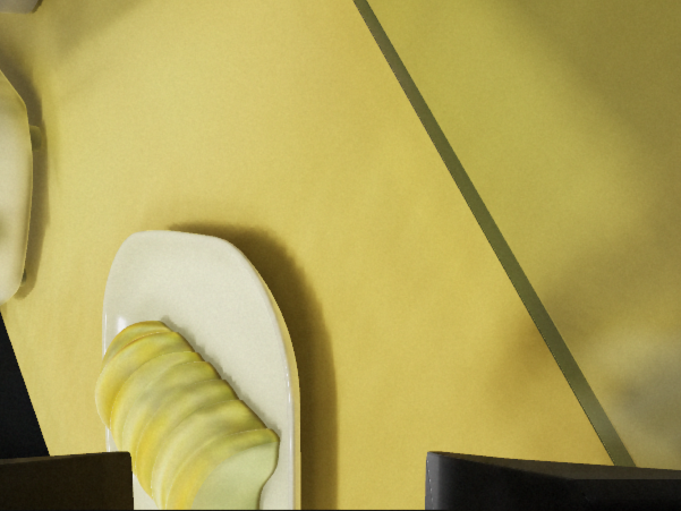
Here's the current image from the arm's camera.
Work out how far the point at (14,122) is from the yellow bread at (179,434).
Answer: 9.7 in
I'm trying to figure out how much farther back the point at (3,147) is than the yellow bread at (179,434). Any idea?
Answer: 6.4 in
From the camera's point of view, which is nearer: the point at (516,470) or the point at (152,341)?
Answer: the point at (516,470)
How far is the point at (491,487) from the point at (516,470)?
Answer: 0.4 in
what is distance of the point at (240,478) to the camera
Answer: 10.0 in
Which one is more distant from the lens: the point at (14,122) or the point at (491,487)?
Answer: the point at (14,122)
